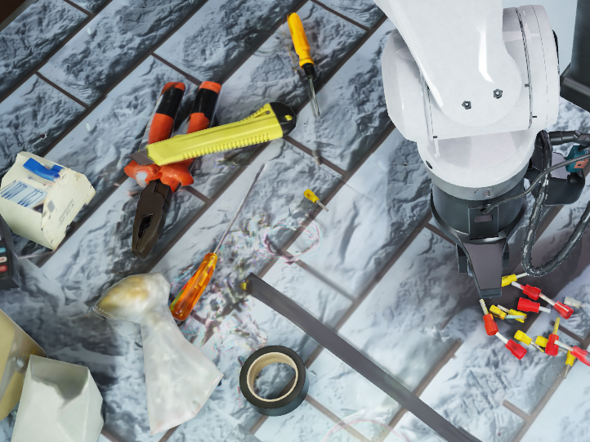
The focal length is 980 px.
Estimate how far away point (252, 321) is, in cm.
87.6
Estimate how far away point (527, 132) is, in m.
0.65
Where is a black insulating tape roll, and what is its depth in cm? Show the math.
Position in the image: (290, 402)
Endpoints: (255, 351), (294, 409)
Apparent size = √((294 - 255)² + (409 - 351)²) = 70 px
Actual size ≈ 6.0 cm
Depth = focal length · actual size / apparent size = 980 · 6.0 / 70 = 84.0 cm
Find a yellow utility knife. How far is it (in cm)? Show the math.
Position in the image: (278, 113)
Endpoints: (139, 165), (294, 113)
Apparent size = √((294 - 139)² + (165 - 113)²) = 163 px
Actual size ≈ 15.9 cm
Depth = focal length · actual size / apparent size = 980 · 15.9 / 163 = 95.6 cm
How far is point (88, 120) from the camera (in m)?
1.01
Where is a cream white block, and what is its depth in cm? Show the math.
Position in the image: (49, 194)
Endpoints: (1, 183), (75, 215)
Apparent size = √((75 - 1)² + (215 - 183)²) = 81 px
Actual size ≈ 7.7 cm
Depth = focal length · actual size / apparent size = 980 · 7.7 / 81 = 93.2 cm
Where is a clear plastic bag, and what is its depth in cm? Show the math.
Position in the image: (182, 372)
Endpoints: (127, 276), (192, 417)
Apparent size = √((192 - 127)² + (417 - 276)²) = 155 px
Actual size ≈ 14.2 cm
Depth = focal length · actual size / apparent size = 980 · 14.2 / 155 = 89.8 cm
